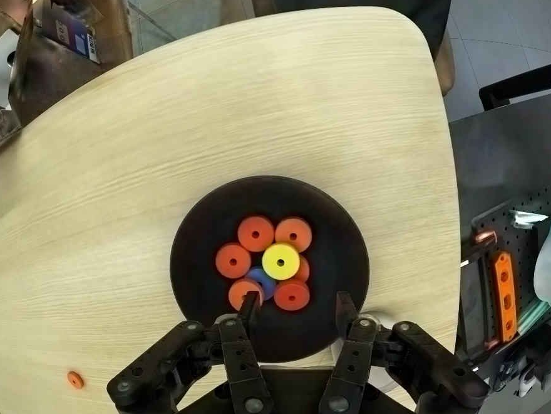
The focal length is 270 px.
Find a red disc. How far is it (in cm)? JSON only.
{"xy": [248, 238], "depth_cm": 26.2}
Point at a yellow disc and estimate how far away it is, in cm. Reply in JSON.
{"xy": [272, 253], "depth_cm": 25.6}
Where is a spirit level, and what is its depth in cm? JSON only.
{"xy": [500, 259], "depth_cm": 34.4}
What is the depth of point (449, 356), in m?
0.090
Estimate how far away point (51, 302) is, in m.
0.292
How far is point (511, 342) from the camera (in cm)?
38.8
